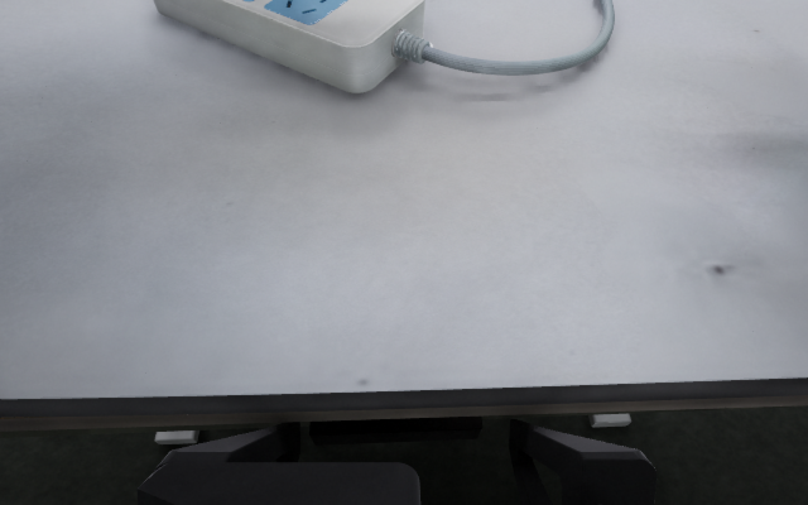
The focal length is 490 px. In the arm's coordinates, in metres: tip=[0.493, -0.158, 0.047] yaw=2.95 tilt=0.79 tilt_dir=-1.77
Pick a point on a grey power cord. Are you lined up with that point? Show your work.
Grey power cord: at (499, 67)
Where the gripper would land, going straight down: (404, 439)
Offset right in the picture ≈ 0.049 m
Offset up in the picture ≈ 0.162 m
Picture right, in the arm's axes = (cos(yaw), sin(yaw)) = (cos(2.95), sin(2.95)) = (-0.982, 0.190)
Picture up, in the arm's axes = (-sin(yaw), cos(yaw)) = (-0.190, -0.982)
Move = offset right × picture right + offset up × picture up = 0.049 × (-0.982, 0.190) + 0.162 × (-0.190, -0.982) = (-0.079, -0.150) m
New position = tip + move = (0.493, -0.158) + (-0.079, -0.150) = (0.414, -0.308) m
Length of the move = √((-0.079)² + (-0.150)²) = 0.170 m
Lined up (within 0.02 m)? 0.170 ≥ 0.02, so no
